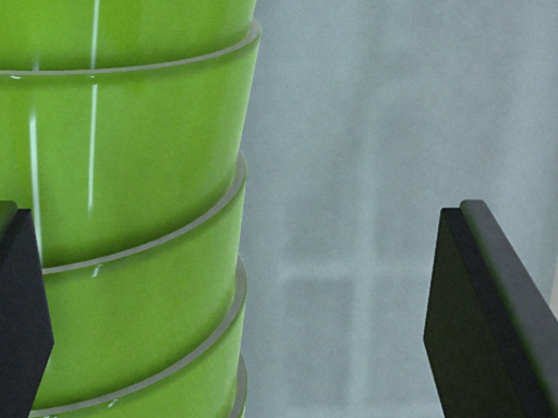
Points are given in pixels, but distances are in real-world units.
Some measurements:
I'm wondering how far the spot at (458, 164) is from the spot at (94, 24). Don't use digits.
One hundred sixty-one millimetres
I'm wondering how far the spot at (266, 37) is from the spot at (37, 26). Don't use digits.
One hundred sixteen millimetres
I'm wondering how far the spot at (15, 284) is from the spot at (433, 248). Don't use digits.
One hundred eighty-eight millimetres
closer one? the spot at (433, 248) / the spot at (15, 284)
The spot at (15, 284)
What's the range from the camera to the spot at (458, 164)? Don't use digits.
Two hundred sixty millimetres
